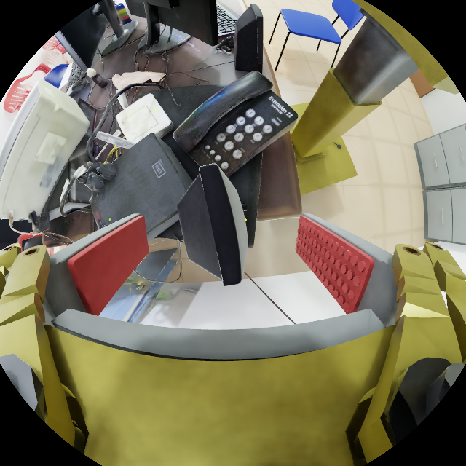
gripper-frame up/down to the white router seen at column 145, row 114 ... Up by 0.170 metres
the black handset seen at column 189, row 138 left or right of hand ... Left
left-right and up-down from the tool axis to the spot at column 234, row 97 ... Right by 0.018 metres, up by 0.165 metres
gap fingertips the black speaker seen at column 226, row 225 ... 0.019 metres
gripper advance to level with the white router seen at column 145, row 114 ... 0.260 metres
